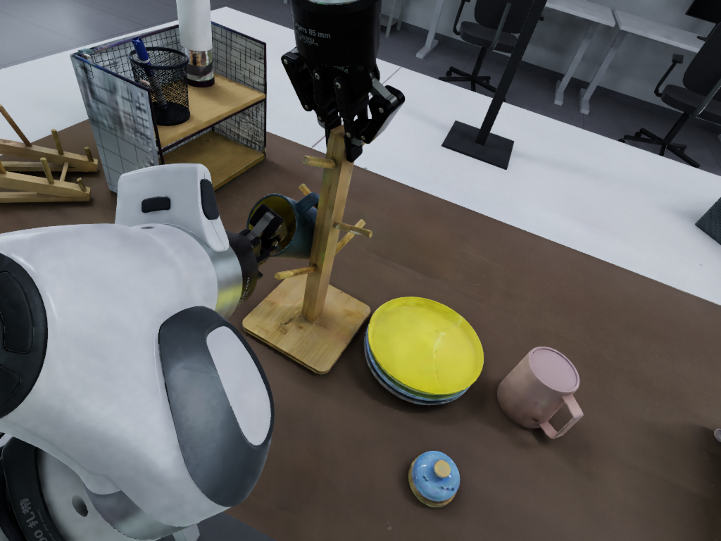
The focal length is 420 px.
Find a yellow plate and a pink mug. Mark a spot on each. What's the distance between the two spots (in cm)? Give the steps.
Yellow plate: at (424, 338), depth ≈ 67.8 cm
Pink mug: at (522, 401), depth ≈ 60.9 cm
Difference in the image plane ≈ 15.4 cm
Depth difference = 67.8 − 60.9 = 6.9 cm
Distance = √(difference in the image plane² + depth difference²) = √(15.4² + 6.9²) = 16.9 cm
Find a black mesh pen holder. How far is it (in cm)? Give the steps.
Location: (180, 113)
Opposite edges: (158, 46), (159, 125)
Apparent span = √((159 − 158)² + (125 − 46)²) = 79 px
True span ≈ 13.2 cm
Distance = focal length × true span / apparent span = 420 × 13.2 / 79 = 70.2 cm
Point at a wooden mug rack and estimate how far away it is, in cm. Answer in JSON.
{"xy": [311, 335], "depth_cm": 66.0}
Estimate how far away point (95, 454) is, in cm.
18.4
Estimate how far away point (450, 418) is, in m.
0.618
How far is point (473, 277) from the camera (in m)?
0.849
